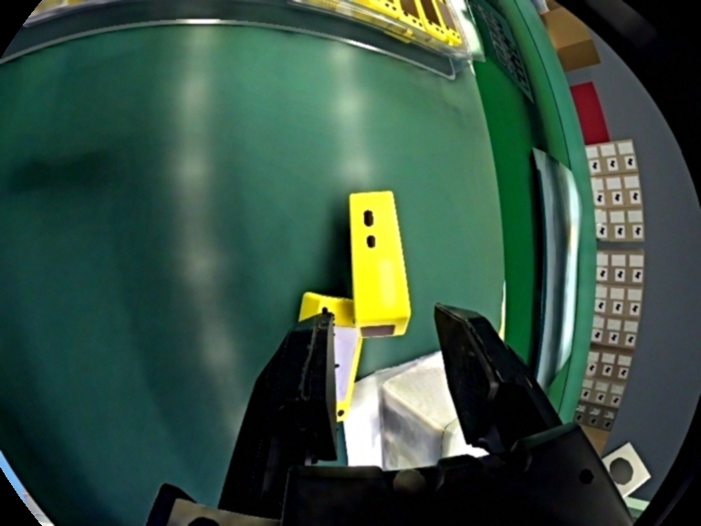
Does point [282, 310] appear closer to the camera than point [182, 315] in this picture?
No.
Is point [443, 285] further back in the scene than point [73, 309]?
Yes.
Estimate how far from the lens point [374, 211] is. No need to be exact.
That's 12 cm.
